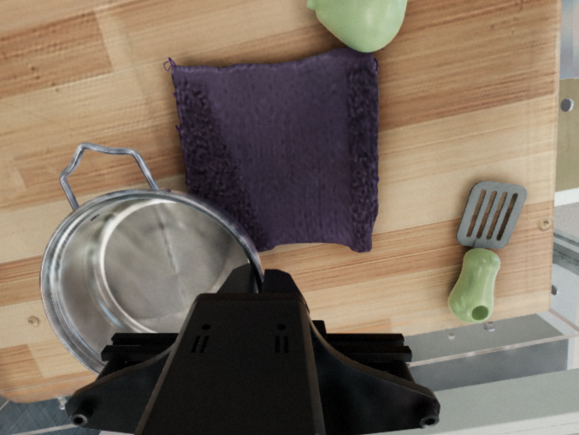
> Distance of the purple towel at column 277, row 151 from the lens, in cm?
approx. 17.2 cm
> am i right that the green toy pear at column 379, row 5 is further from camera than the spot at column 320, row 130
no
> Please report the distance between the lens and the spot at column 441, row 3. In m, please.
approx. 0.165 m
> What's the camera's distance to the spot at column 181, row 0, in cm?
approx. 16.1 cm
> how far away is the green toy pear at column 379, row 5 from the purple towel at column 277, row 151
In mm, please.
approx. 77 mm
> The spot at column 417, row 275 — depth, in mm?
approx. 208 mm
